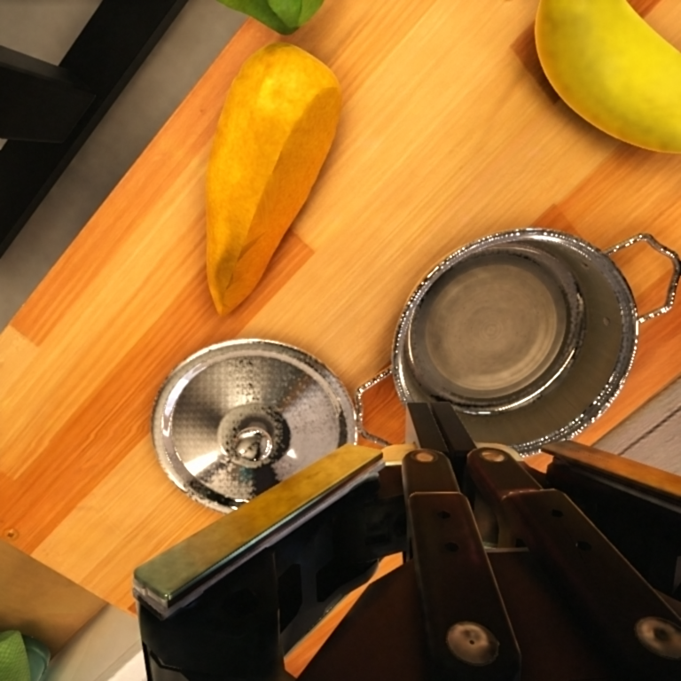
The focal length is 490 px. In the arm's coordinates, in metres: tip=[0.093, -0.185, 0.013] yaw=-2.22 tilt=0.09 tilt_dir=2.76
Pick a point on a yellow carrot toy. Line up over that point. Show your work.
Yellow carrot toy: at (277, 111)
Going straight down, the gripper lands at: (402, 366)
Error right in the picture ≈ -0.047 m
Error up in the picture ≈ 0.100 m
Picture right, in the arm's axes = (cos(yaw), sin(yaw)) = (cos(-2.22), sin(-2.22)) = (-0.605, -0.797)
Picture up, in the arm's axes = (-sin(yaw), cos(yaw)) = (0.797, -0.605)
Move = error right × picture right + error up × picture up = -0.047 × (-0.605, -0.797) + 0.100 × (0.797, -0.605) = (0.108, -0.023) m
New position = tip + move = (0.093, -0.185) + (0.108, -0.023) = (0.201, -0.208) m
Distance to move = √(0.108² + (-0.023)²) = 0.110 m
Already lined up (within 0.02 m)? 0.110 ≥ 0.02, so no
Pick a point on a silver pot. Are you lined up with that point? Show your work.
Silver pot: at (532, 373)
Going straight down, the gripper lands at: (402, 366)
Error right in the picture ≈ 0.065 m
Error up in the picture ≈ -0.011 m
Picture right, in the arm's axes = (cos(yaw), sin(yaw)) = (cos(-2.22), sin(-2.22)) = (-0.605, -0.797)
Picture up, in the arm's axes = (-sin(yaw), cos(yaw)) = (0.797, -0.605)
Move = error right × picture right + error up × picture up = 0.065 × (-0.605, -0.797) + (-0.011) × (0.797, -0.605) = (-0.048, -0.045) m
New position = tip + move = (0.093, -0.185) + (-0.048, -0.045) = (0.045, -0.230) m
Distance to move = √((-0.048)² + (-0.045)²) = 0.066 m
Lined up (within 0.02 m)? 0.066 ≥ 0.02, so no
